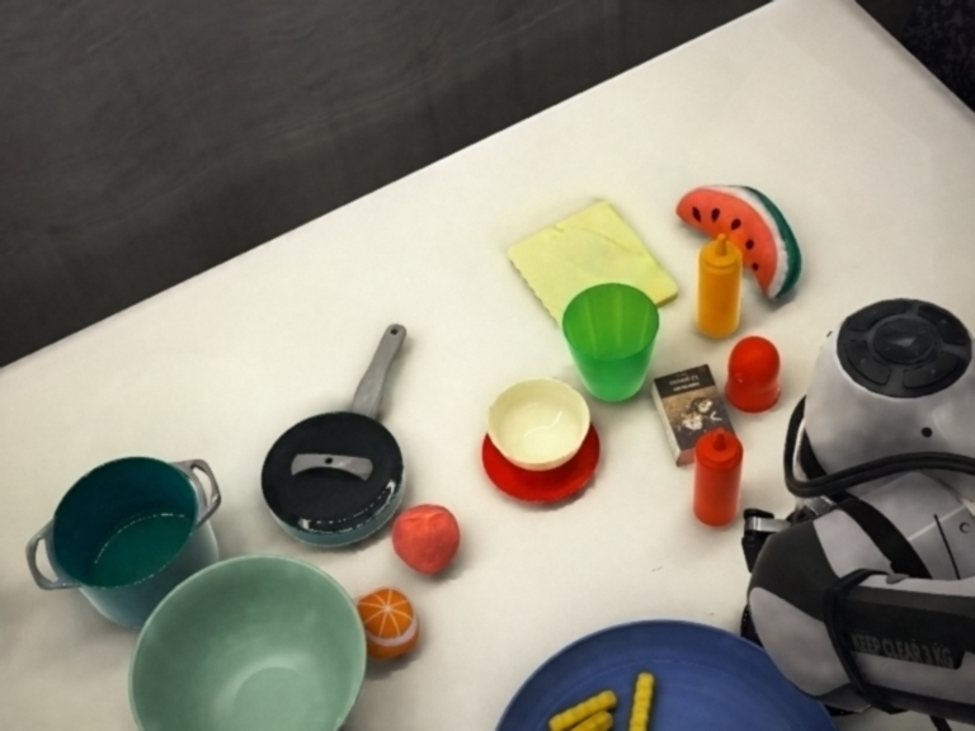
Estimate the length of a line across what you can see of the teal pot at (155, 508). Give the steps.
Real size ≈ 13.3 cm
Edge pixels: (70, 588), (209, 467)
Size in the image = √((209 − 70)² + (588 − 467)²) = 184 px
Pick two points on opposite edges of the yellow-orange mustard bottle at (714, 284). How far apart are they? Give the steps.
Real size ≈ 3.4 cm
Edge pixels: (698, 284), (741, 286)
Size in the image = √((741 − 698)² + (286 − 284)²) = 43 px
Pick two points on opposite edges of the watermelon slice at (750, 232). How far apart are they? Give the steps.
Real size ≈ 11.8 cm
Edge pixels: (700, 186), (799, 276)
Size in the image = √((799 − 700)² + (276 − 186)²) = 134 px
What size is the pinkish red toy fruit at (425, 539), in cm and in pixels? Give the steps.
Real size ≈ 5.2 cm
Edge pixels: (425, 504), (425, 573)
Size in the image = 573 − 504 = 69 px
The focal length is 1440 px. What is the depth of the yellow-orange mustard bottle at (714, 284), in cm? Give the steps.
Distance from the camera = focal length × real size / size in the image = 1440 × 3.4 / 43 = 113.9 cm
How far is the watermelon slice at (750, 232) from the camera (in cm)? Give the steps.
Distance from the camera = focal length × real size / size in the image = 1440 × 11.8 / 134 = 126.8 cm
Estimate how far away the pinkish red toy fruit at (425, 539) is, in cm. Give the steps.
Distance from the camera = focal length × real size / size in the image = 1440 × 5.2 / 69 = 108.5 cm
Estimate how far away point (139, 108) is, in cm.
143.1
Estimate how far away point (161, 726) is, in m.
1.001
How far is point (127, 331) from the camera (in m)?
1.284
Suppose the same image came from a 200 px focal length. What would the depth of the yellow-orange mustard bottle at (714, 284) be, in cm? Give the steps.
Distance from the camera = focal length × real size / size in the image = 200 × 3.4 / 43 = 15.8 cm
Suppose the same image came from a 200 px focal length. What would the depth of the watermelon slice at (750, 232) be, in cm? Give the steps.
Distance from the camera = focal length × real size / size in the image = 200 × 11.8 / 134 = 17.6 cm
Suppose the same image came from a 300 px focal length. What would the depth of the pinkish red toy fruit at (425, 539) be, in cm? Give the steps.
Distance from the camera = focal length × real size / size in the image = 300 × 5.2 / 69 = 22.6 cm
